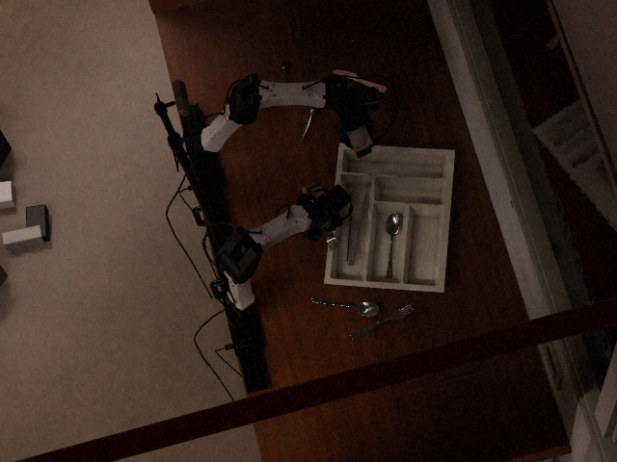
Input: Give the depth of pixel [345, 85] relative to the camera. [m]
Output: 4.19 meters
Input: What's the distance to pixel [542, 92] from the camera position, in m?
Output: 3.55 meters
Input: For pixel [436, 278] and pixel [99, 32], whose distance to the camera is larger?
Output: pixel [99, 32]
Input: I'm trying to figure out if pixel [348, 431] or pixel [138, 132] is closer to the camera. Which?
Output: pixel [348, 431]
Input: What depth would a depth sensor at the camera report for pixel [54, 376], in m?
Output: 5.14 meters
